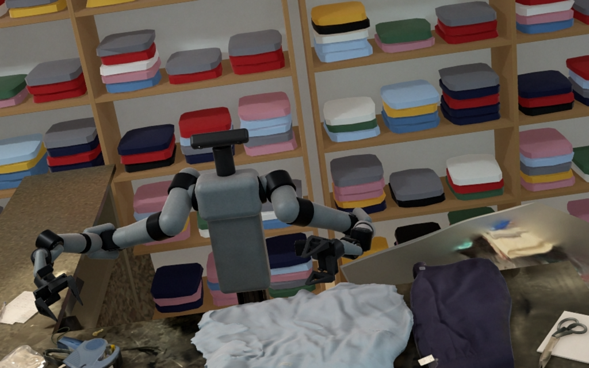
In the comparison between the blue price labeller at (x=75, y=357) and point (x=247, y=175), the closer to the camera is the blue price labeller at (x=75, y=357).
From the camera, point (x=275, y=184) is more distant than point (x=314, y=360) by 0.5 m.
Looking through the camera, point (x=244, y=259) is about 2.7 m away.
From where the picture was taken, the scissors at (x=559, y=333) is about 2.1 m away.
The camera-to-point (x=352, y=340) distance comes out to 2.2 m.
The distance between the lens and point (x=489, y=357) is 2.0 m.
